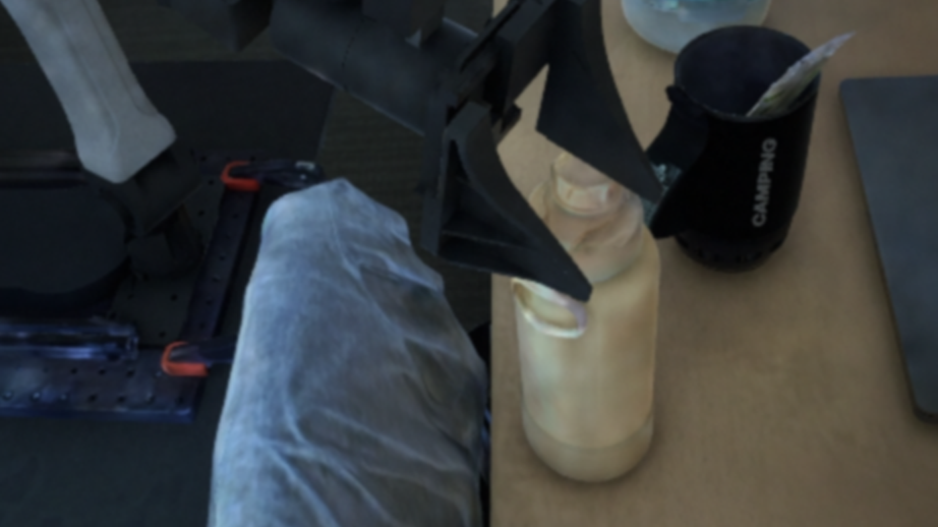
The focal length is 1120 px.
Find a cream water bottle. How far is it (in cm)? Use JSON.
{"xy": [598, 408], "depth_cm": 72.8}
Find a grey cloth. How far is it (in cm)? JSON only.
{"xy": [329, 384], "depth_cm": 69.8}
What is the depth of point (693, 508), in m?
0.773
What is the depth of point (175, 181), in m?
0.910
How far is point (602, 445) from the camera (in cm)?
75.9
